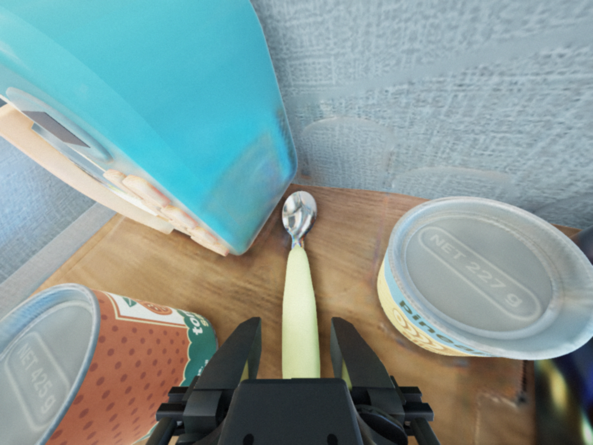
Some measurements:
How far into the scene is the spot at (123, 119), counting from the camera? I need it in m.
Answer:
Its depth is about 0.065 metres.
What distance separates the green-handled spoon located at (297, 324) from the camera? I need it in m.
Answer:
0.119 metres from the camera.
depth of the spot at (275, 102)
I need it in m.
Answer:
It's 0.127 metres away.
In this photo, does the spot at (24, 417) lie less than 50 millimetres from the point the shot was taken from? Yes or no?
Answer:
no
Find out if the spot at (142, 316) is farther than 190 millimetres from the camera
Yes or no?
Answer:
no
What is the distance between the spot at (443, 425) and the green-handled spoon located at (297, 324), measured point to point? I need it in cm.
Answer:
I get 8.4 centimetres.
